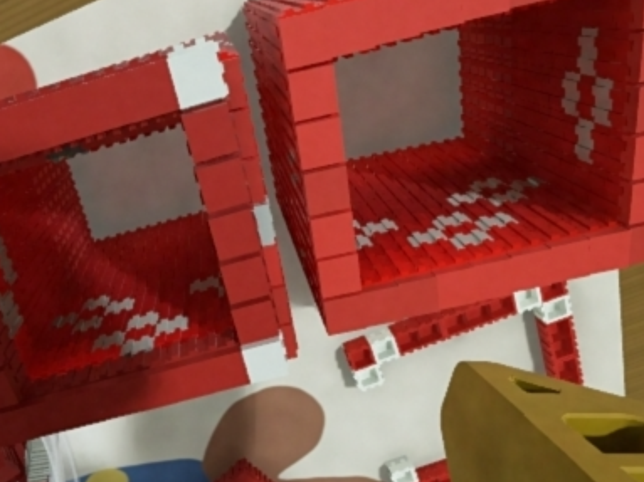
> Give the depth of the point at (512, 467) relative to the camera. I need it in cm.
8cm, roughly.
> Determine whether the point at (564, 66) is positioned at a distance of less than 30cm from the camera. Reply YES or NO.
YES
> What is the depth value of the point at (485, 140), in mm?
The camera is 181mm from the point at (485, 140).
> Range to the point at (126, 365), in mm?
105mm.
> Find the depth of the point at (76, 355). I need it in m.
The depth is 0.12m.
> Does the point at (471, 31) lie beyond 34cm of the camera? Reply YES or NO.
NO
